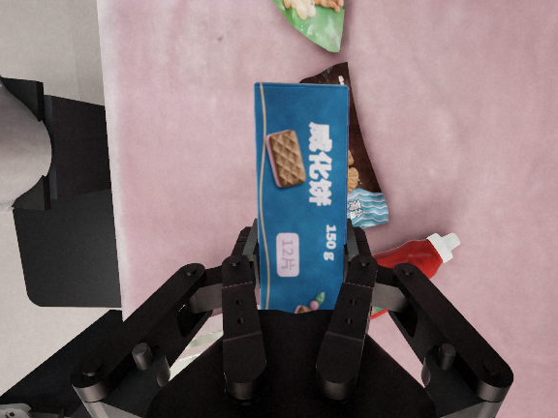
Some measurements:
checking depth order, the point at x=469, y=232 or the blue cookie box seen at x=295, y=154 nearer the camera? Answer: The blue cookie box seen at x=295, y=154
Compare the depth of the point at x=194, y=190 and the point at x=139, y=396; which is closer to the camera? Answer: The point at x=139, y=396
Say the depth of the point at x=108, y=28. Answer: 428 mm
